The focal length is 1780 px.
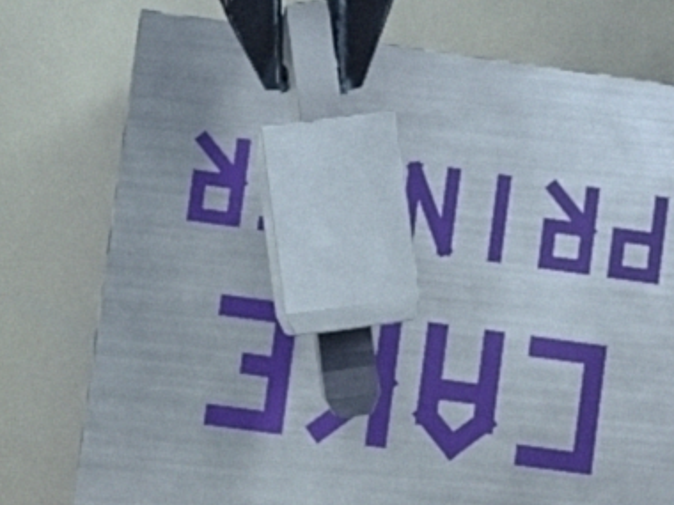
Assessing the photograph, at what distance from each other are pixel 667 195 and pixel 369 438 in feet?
0.215

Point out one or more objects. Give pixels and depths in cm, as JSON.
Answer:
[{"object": "light grey block", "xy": [334, 295], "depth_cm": 23.4}]

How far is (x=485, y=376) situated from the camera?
0.301 meters

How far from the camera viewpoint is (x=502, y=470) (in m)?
0.301

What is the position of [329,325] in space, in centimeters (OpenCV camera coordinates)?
(-0.1, 1.0, 23.4)

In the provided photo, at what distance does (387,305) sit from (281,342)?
0.218 feet

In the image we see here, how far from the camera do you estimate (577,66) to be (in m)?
0.387

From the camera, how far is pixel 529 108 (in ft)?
0.995

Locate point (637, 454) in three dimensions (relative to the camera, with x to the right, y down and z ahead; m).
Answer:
(0.051, 0.034, 0.303)

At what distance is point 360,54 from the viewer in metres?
0.255

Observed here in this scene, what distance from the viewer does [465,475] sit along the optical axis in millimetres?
300

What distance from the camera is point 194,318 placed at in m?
0.297

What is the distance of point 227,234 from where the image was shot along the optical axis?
0.298 metres
